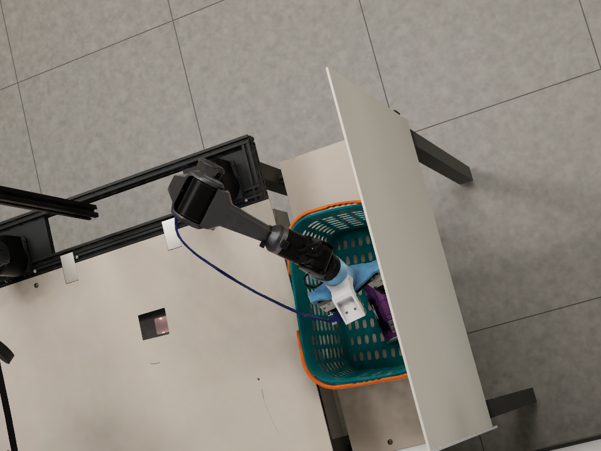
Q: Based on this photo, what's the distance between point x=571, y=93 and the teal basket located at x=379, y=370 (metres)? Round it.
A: roughly 1.1 m
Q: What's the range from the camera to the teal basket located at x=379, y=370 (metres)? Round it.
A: Looks like 2.5 m.
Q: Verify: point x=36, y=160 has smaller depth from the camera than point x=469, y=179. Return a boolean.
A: False
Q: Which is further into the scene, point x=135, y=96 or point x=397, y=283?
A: Point x=135, y=96 is more distant.
